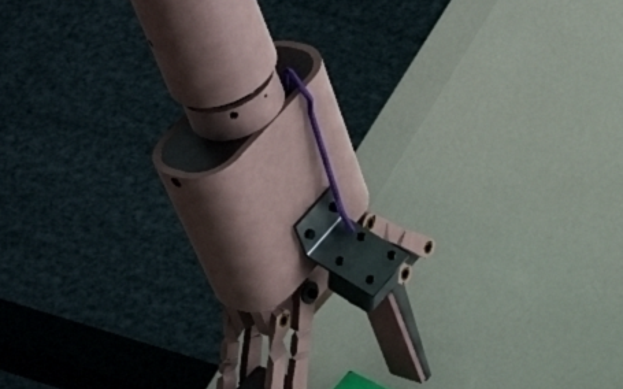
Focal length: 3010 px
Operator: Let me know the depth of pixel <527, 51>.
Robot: Roughly 1.58 m.
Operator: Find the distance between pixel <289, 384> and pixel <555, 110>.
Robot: 0.30 m
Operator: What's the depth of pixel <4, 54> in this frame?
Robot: Depth: 2.73 m.
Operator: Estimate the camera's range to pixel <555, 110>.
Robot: Looks like 1.55 m.
